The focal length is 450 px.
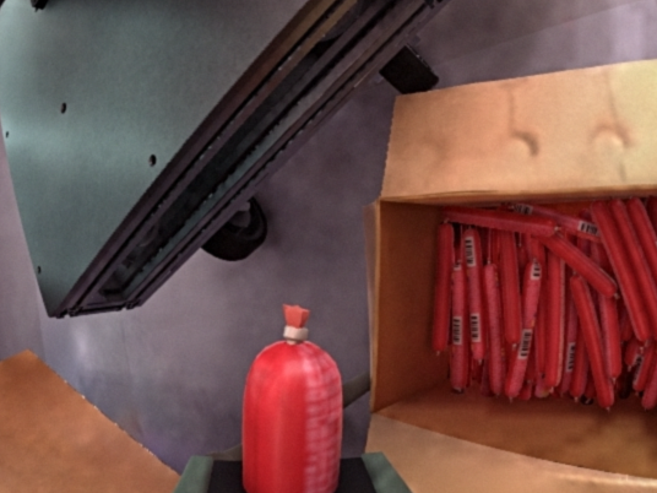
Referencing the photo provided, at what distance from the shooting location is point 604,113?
28.1cm

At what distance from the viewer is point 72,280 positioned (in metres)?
0.417

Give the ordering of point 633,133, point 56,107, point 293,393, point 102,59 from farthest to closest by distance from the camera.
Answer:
point 56,107 → point 102,59 → point 633,133 → point 293,393

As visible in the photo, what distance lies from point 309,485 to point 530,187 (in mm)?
278

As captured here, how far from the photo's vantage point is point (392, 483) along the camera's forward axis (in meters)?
0.073

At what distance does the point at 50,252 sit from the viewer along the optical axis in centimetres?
44.3

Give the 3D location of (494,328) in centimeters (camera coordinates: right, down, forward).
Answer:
(17.4, 8.7, 45.2)

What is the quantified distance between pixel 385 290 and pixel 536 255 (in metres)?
0.168

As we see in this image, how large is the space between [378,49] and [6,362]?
0.392 meters

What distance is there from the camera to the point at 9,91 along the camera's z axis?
51.9 centimetres

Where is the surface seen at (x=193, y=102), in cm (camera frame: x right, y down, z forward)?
(-10.0, -10.7, 31.6)

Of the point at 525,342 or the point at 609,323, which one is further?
the point at 525,342

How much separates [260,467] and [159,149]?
317mm

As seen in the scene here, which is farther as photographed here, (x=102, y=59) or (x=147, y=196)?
(x=102, y=59)

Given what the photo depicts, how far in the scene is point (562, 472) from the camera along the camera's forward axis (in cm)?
28.3

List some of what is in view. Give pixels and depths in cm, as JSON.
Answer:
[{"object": "red sausage", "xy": [596, 274], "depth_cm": 38.0}]

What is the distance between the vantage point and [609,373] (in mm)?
371

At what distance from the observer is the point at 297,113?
1.260 ft
